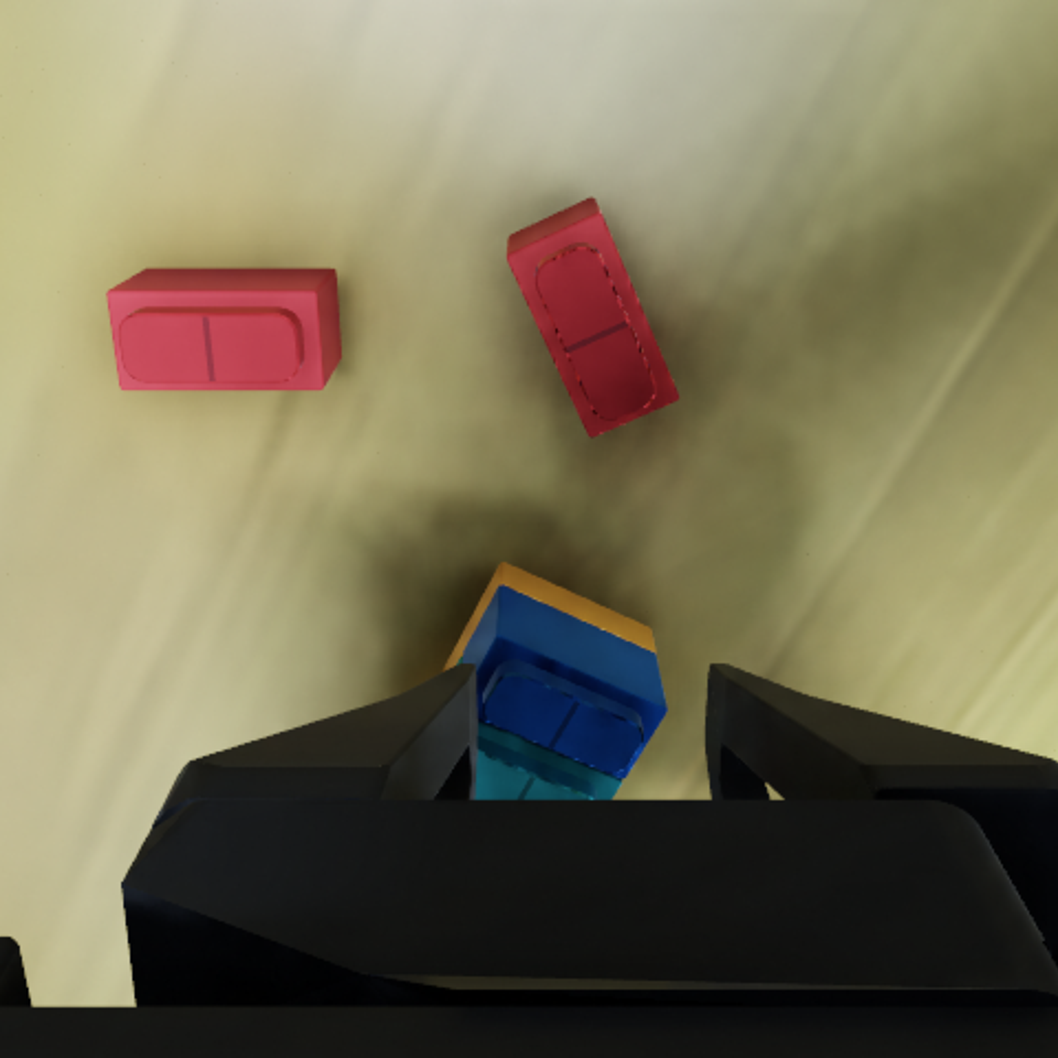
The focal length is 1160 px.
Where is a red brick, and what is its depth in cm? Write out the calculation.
Location: (583, 254)
Edges: (546, 218), (633, 418)
Size in the image = sqrt((633 - 546)^2 + (418 - 218)^2) = 218 px
True size: about 3.4 cm
Depth = focal length * true size / size in the image = 1160 * 3.4 / 218 = 18.1 cm
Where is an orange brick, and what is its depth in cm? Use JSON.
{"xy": [541, 591], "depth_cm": 20.8}
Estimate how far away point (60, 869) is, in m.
0.24
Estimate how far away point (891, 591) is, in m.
0.21
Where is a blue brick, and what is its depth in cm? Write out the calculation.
Location: (545, 684)
Edges: (468, 641), (658, 726)
Size in the image = sqrt((658 - 468)^2 + (726 - 641)^2) = 208 px
True size: about 3.6 cm
Depth = focal length * true size / size in the image = 1160 * 3.6 / 208 = 20.1 cm
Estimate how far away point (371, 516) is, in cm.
20.8
